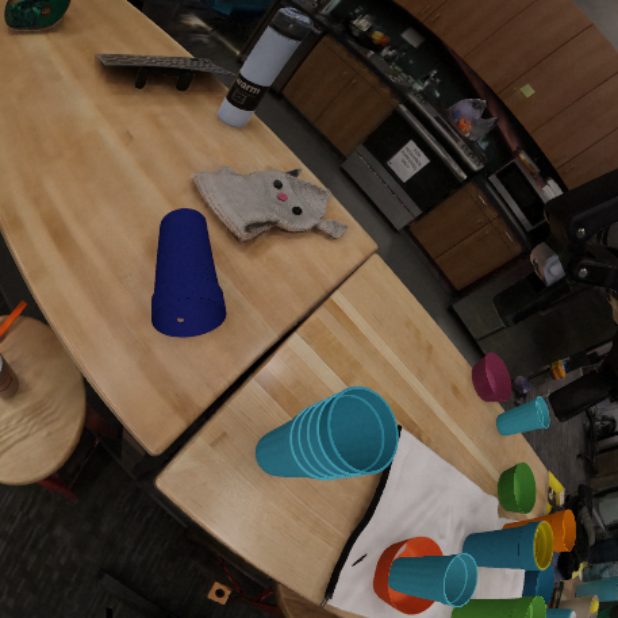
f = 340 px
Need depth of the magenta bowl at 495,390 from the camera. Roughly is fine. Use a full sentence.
The image puts the magenta bowl at 495,390 at a depth of 72 cm.
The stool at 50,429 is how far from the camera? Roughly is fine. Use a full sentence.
The depth of the stool at 50,429 is 49 cm.
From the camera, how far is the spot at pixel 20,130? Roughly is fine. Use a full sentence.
The depth of the spot at pixel 20,130 is 38 cm.
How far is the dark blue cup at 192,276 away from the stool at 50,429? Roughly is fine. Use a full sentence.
The 3D distance between the dark blue cup at 192,276 and the stool at 50,429 comes to 45 cm.
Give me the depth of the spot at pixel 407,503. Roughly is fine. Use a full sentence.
The spot at pixel 407,503 sits 45 cm from the camera.
